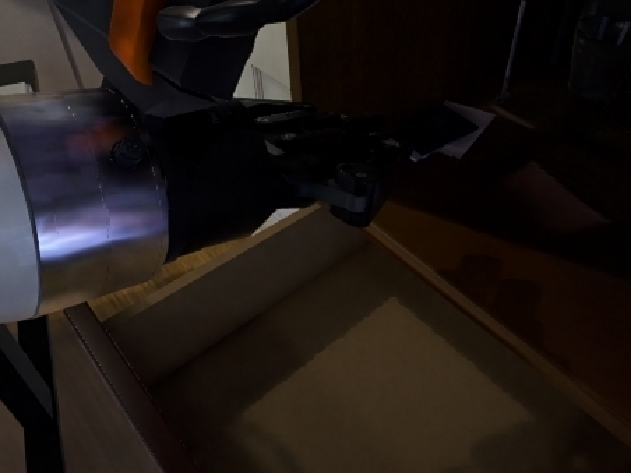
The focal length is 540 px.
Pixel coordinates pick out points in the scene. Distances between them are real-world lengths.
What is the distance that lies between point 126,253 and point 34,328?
1562 mm

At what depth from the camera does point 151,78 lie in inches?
7.92

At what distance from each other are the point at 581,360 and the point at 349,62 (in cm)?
28.1

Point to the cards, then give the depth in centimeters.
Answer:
(462, 123), 51.7 centimeters

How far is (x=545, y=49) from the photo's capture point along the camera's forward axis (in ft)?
1.913

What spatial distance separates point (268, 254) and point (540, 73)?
0.382 metres

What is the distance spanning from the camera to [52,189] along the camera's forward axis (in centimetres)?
19.8

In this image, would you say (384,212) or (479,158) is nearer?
(384,212)

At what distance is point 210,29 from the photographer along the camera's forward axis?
16.2 cm

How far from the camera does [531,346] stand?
349mm

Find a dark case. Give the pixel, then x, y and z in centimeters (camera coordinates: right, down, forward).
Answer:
(553, 35), at (27.2, -22.9, 56.5)

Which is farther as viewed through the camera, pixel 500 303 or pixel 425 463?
pixel 425 463

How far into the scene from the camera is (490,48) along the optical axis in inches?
21.72

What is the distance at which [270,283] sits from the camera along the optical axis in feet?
1.683

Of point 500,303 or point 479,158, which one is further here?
point 479,158

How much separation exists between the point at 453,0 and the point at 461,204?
0.193m

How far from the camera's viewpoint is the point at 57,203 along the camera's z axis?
7.83 inches

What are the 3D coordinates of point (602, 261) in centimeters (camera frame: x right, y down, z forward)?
(22.0, 2.0, 39.3)

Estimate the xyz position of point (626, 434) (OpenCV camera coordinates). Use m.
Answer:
(0.186, 0.119, 0.316)

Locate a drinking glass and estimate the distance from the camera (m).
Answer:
(600, 63), 0.502 m
